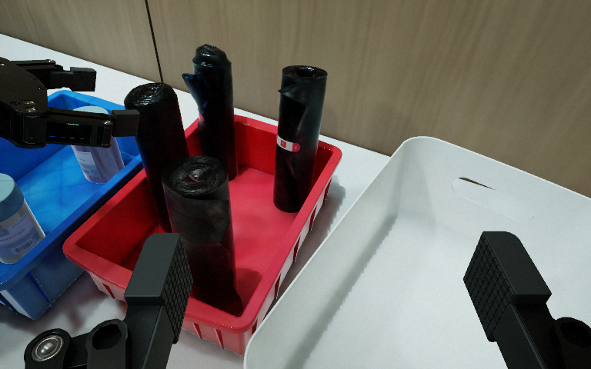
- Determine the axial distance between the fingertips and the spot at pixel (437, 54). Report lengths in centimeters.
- Looks like 38.2 centimeters.
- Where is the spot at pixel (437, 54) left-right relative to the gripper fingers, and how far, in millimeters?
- 153 millimeters to the right, approximately.
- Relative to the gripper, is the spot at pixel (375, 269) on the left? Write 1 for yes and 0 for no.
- 0
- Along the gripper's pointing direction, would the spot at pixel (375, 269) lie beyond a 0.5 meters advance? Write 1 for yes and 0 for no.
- 0
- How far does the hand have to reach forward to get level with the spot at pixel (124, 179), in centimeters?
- Something like 25.4 centimeters.
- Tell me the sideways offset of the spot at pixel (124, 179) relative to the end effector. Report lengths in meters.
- Something like 0.183 meters to the left.
